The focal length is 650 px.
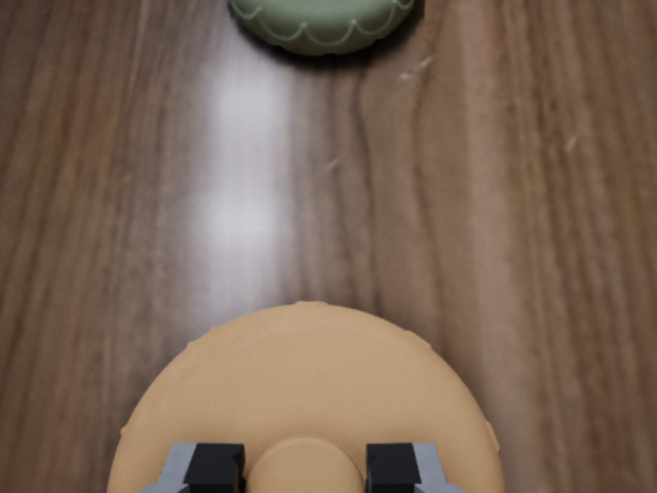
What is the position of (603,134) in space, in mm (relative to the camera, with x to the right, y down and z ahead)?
(85, -35, 201)

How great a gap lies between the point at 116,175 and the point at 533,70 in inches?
5.30

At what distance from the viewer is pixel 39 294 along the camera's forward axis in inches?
7.14

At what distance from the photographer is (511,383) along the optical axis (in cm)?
17.3

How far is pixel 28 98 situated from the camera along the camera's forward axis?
0.669 feet

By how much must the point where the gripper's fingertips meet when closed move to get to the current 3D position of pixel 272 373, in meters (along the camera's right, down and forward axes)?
(-0.008, -0.018, 0.012)

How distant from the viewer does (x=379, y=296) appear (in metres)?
0.182

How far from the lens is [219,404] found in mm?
152

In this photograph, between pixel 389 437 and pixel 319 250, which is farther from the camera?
pixel 319 250

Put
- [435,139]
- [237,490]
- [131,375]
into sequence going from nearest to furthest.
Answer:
1. [237,490]
2. [131,375]
3. [435,139]

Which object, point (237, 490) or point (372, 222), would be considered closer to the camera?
point (237, 490)

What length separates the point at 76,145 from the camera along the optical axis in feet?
0.650

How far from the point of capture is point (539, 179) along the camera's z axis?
19.5cm

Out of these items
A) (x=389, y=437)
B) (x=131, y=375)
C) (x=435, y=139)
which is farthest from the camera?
(x=435, y=139)

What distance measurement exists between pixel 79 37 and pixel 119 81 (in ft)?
0.074

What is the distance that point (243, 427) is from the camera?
5.91 inches

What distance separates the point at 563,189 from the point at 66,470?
158 millimetres

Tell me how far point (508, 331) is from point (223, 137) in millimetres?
102

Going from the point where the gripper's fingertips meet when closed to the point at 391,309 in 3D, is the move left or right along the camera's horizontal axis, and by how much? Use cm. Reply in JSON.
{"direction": "right", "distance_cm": 2.3}

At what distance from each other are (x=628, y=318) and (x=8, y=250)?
0.576 ft

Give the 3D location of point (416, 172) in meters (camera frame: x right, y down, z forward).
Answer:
(0.026, -0.022, 0.196)

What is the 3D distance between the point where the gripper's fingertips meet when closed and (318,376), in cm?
2.1

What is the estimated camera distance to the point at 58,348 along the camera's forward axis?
0.577 ft

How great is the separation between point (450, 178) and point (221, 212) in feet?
0.226

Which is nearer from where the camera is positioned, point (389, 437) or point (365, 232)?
point (389, 437)

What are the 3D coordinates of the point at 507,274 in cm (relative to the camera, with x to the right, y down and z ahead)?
(5.1, 0.8, 18.4)
